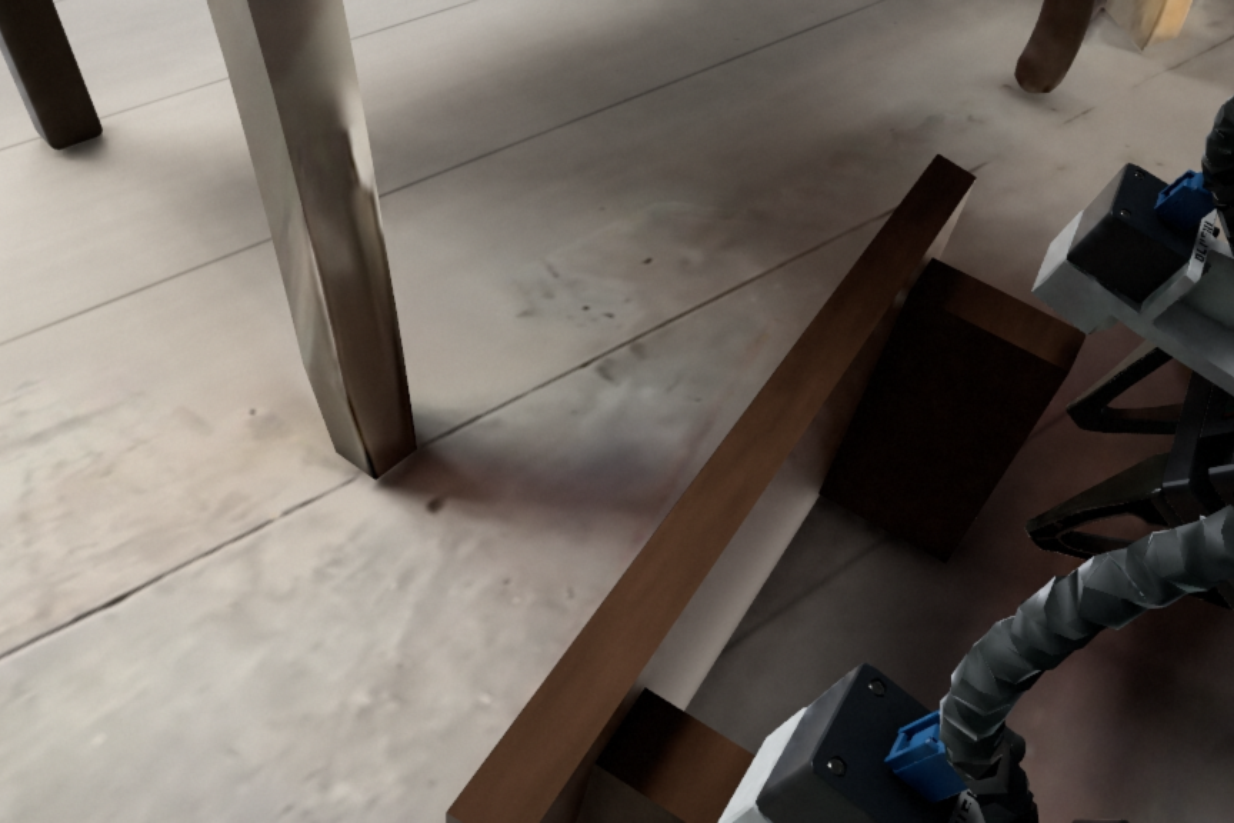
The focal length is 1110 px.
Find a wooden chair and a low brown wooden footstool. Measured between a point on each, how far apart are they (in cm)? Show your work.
Wooden chair: pixel (343, 235), depth ≈ 42.5 cm
Low brown wooden footstool: pixel (953, 389), depth ≈ 43.0 cm
Gap in the image plane ≈ 24.2 cm
Depth gap = 43.0 − 42.5 = 0.5 cm
Straight-line distance = √(gap in the image plane² + depth gap²) = √(24.2² + 0.5²) = 24.2 cm
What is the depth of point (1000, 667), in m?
0.16
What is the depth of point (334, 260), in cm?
42.7
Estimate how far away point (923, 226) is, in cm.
40.4
